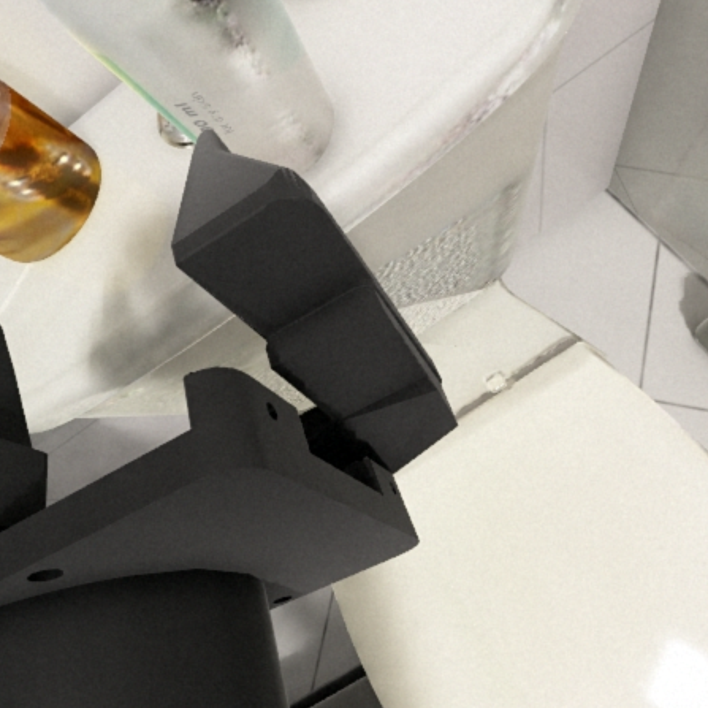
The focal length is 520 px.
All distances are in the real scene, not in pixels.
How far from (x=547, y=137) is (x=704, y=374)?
0.434 metres

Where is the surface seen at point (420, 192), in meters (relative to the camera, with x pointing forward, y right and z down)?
(0.309, 0.038, -0.096)

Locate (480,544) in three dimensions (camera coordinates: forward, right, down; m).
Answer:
(0.502, 0.111, 0.170)

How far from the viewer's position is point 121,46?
0.150 metres

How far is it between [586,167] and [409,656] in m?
0.697

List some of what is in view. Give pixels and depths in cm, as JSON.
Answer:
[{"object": "amber liquid bottle", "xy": [32, 178], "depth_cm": 24.3}]

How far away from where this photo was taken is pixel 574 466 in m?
0.493

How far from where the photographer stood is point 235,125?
0.194 m

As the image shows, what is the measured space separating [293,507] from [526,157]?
0.342m

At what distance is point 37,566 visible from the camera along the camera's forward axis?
57 millimetres

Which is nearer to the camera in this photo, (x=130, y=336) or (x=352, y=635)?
(x=130, y=336)

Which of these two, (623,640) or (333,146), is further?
(623,640)

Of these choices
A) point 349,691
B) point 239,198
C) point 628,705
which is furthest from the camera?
point 349,691

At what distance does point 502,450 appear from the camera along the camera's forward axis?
0.512m

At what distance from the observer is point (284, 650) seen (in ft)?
3.043

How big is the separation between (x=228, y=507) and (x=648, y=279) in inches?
37.61

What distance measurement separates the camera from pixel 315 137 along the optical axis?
0.226m

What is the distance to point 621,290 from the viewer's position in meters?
0.887
